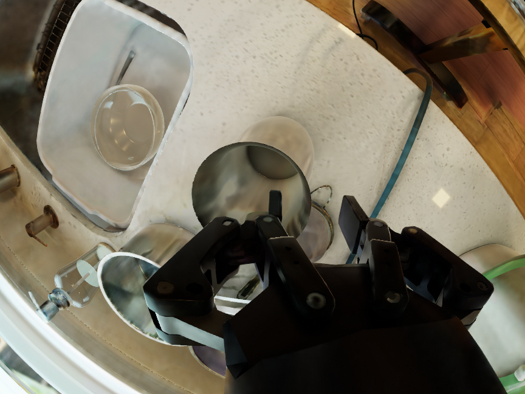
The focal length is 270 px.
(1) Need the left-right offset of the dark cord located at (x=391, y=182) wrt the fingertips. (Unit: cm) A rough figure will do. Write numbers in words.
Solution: eleven centimetres to the right
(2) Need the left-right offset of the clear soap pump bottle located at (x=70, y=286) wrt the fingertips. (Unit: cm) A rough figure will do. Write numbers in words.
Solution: thirty-four centimetres to the left
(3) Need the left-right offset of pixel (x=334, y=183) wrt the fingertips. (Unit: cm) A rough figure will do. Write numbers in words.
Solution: five centimetres to the right
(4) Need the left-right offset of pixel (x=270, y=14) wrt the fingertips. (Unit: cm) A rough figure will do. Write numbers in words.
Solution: three centimetres to the left
